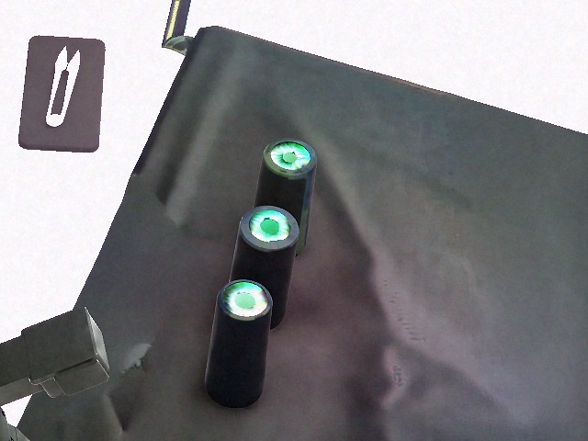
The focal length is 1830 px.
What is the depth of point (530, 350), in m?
1.65
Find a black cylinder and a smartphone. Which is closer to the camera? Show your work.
Black cylinder: pixel (236, 390), depth ~ 155.5 cm
Smartphone: pixel (37, 85), depth ~ 182.1 cm
Compare the depths: 155.5 < 182.1
Closer: black cylinder
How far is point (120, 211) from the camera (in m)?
1.72
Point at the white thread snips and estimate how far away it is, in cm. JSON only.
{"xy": [57, 119], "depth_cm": 178.4}
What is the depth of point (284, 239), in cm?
156.3
